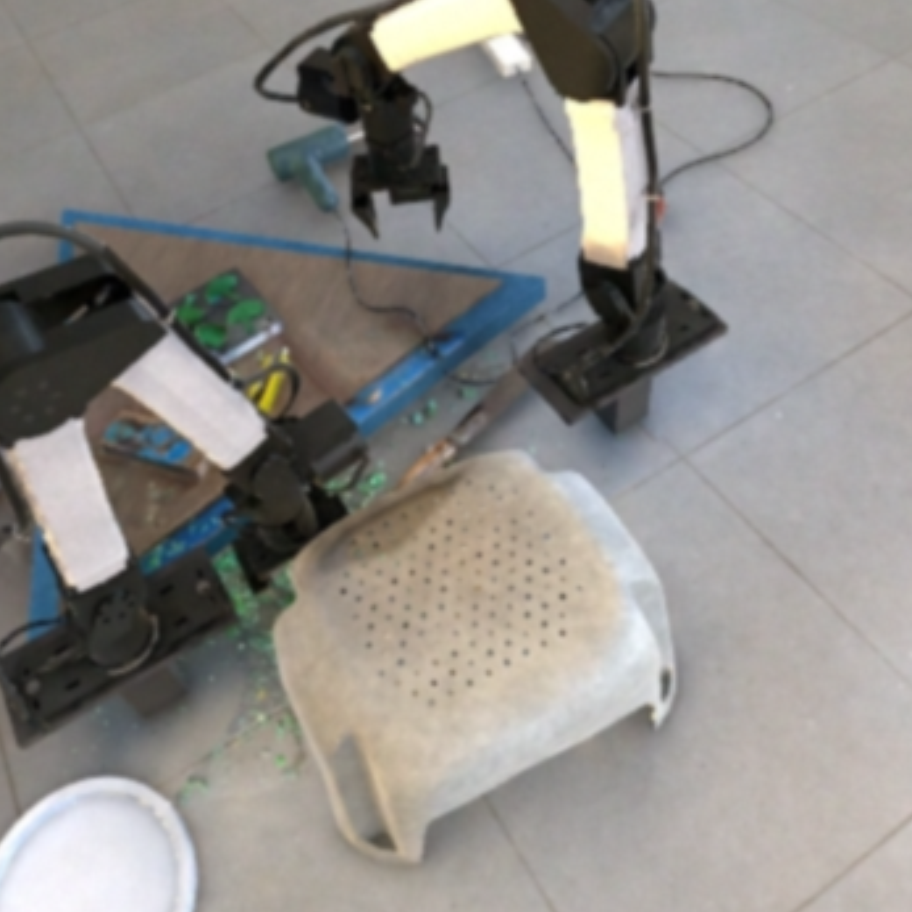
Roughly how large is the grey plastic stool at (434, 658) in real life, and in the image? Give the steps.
Real span ≈ 32.5 cm
Opposite edges: (304, 732), (637, 544)
Apparent span = √((637 − 304)² + (732 − 544)²) = 382 px
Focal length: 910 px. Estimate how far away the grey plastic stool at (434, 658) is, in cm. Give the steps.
Distance = focal length × real span / apparent span = 910 × 32.5 / 382 = 77.4 cm
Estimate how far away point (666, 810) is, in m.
0.837
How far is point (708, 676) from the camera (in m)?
0.909
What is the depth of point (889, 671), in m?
0.889
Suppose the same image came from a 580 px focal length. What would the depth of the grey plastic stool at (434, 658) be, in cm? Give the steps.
Distance = focal length × real span / apparent span = 580 × 32.5 / 382 = 49.3 cm
